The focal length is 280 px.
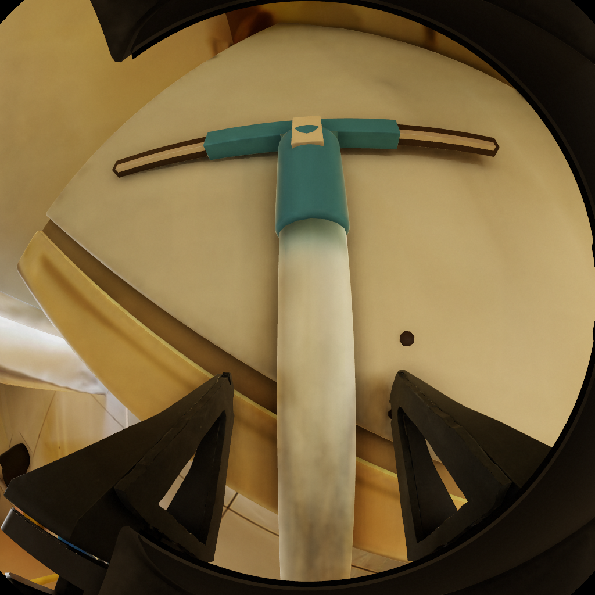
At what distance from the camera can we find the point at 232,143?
0.138 metres

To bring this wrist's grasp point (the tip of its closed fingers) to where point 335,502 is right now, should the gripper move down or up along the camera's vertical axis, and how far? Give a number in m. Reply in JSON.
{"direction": "down", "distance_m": 0.032}

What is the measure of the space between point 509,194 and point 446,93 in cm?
11.7

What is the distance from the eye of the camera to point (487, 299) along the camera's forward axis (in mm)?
114

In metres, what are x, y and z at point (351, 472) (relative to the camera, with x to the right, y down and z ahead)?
(0.018, 0.058, 0.078)

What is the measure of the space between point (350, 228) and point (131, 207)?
0.131 meters

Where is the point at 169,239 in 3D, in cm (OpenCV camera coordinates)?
(-6.7, -3.1, 13.4)

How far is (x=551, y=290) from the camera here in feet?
0.368

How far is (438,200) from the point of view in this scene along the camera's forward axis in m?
0.133

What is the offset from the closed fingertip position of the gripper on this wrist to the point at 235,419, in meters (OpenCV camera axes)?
(-0.031, 0.018, 0.008)

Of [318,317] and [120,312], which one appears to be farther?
[120,312]

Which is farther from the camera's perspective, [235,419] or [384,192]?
[384,192]

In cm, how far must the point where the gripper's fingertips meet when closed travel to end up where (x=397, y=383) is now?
3.1

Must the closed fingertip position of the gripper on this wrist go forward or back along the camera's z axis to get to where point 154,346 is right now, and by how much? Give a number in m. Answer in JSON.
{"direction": "forward", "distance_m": 0.021}

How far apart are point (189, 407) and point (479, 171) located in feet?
0.647

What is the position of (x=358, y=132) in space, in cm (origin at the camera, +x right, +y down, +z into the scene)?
(3.3, -8.9, 12.9)

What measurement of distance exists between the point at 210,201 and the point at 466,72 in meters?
0.303

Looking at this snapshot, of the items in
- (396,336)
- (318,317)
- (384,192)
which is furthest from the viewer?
(384,192)

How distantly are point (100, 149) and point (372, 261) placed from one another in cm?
23.6

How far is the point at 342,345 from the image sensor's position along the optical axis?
0.088 m

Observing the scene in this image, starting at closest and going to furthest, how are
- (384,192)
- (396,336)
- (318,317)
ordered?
(318,317)
(396,336)
(384,192)

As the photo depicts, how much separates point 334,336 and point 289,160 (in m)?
0.076

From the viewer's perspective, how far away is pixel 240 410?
10.8 centimetres

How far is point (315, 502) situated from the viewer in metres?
0.070

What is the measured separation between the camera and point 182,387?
0.366ft

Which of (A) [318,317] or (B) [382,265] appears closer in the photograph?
(A) [318,317]

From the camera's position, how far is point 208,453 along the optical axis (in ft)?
0.260
